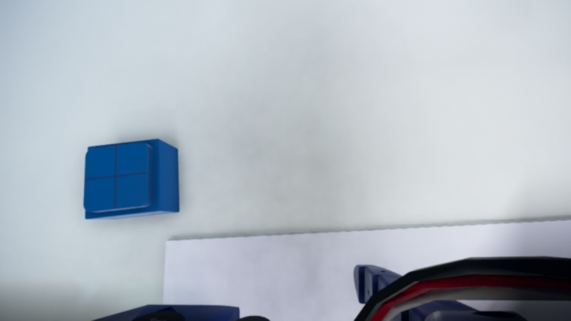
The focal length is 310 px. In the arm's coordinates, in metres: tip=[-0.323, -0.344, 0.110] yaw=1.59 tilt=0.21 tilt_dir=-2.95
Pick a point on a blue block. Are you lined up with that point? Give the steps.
Blue block: pixel (128, 185)
Going straight down, the gripper lands at: (307, 260)
Gap right in the image: about -0.071 m
Gap up in the image: about 0.030 m
Image right, in the arm's axes = (cos(yaw), sin(yaw)) = (cos(1.59), sin(1.59)) = (-0.019, 1.000)
Image up, in the arm's axes = (-sin(yaw), cos(yaw)) = (-1.000, -0.019)
Move = gap right * image right + gap up * image up = -0.071 * (-0.019, 1.000) + 0.030 * (-1.000, -0.019) = (-0.029, -0.072) m
New position = tip + move = (-0.323, -0.344) + (-0.029, -0.072) = (-0.352, -0.416) m
Distance to move = sqrt((-0.029)^2 + (-0.072)^2) = 0.078 m
Lined up (within 0.02 m)? 0.078 >= 0.02, so no
